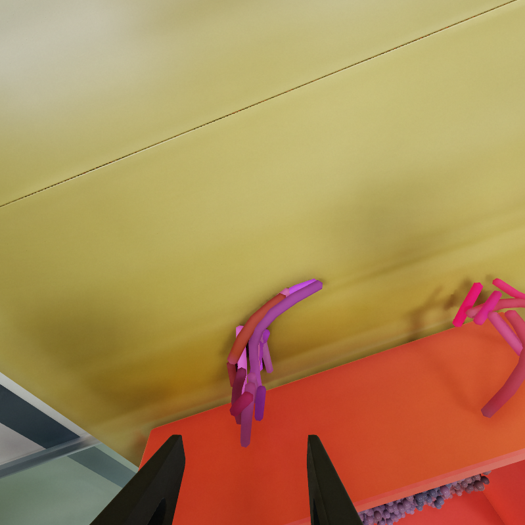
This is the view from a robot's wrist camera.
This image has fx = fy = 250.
Prompt: Work out how far left or right the point at (x=328, y=379) is from the claw. Answer in a sentence.
Response: Lining my fingers up with the point at (x=328, y=379) takes a sideways move of 41 mm to the right.

Prompt: Robot, is the purple strands at (x=278, y=304) under 130 mm from your finger tips? Write 1 for yes and 0 for no.
Response: 1

Prompt: Which way is the point at (x=435, y=456) from the hand, and how far along each of the hand's axes? Answer in a sentence.
Response: In the tool frame, the point at (x=435, y=456) is offset from the fingertips by 77 mm to the right, 23 mm down and 12 mm forward.

Prompt: lateral delta fingertips to the point at (x=332, y=422)
Answer in a sentence.
Response: The sideways correction needed to align the end effector with the point at (x=332, y=422) is 39 mm to the right.

Prompt: Along the approach axis only, how far from the fingertips to the point at (x=328, y=379)? Answer in a sentence.
Response: In the pointing direction, the distance still to close between the jaws and the point at (x=328, y=379) is 57 mm.

Prompt: How far does the TCP still need to travel forward to reach the level of the point at (x=332, y=422)? Answer in a sentence.
Response: Measured along the approach axis, the fingertips are short of the point at (x=332, y=422) by 34 mm.

